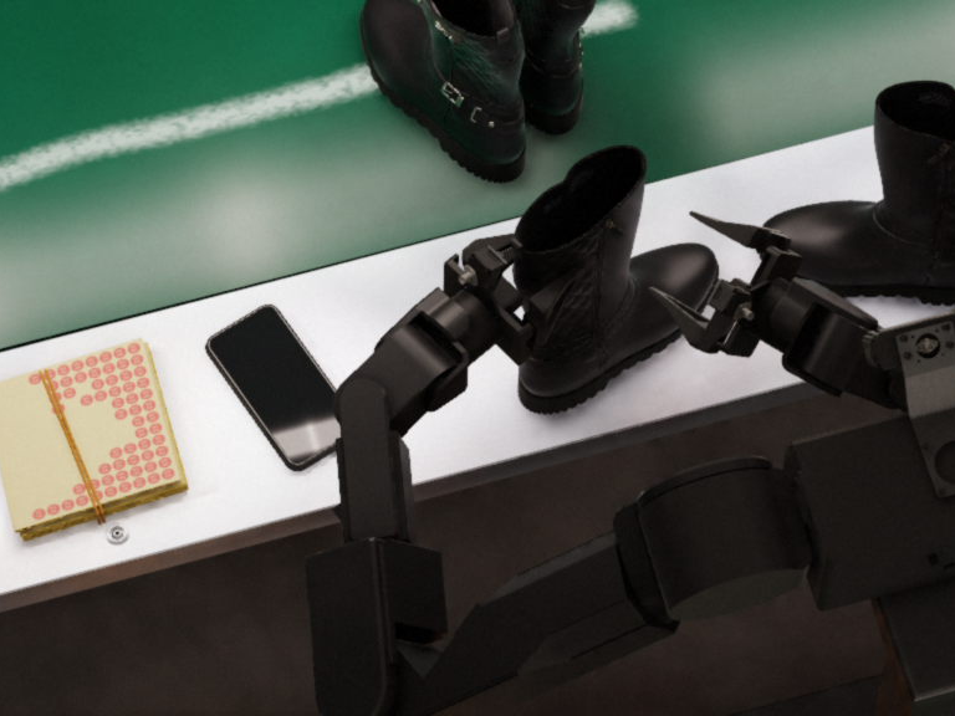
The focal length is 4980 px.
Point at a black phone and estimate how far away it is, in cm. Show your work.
Location: (279, 389)
Endpoints: (247, 411), (316, 362)
Size in the image = sqrt((316 - 247)^2 + (411 - 362)^2) = 85 px
Real size ≈ 8.1 cm
Distance from the camera = focal length * real size / size in the image = 4980 * 8.1 / 85 = 474.6 cm
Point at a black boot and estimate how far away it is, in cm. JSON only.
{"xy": [456, 42], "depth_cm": 462.0}
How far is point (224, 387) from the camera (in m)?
4.716
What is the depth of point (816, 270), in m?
4.738
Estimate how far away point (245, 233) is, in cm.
480.9
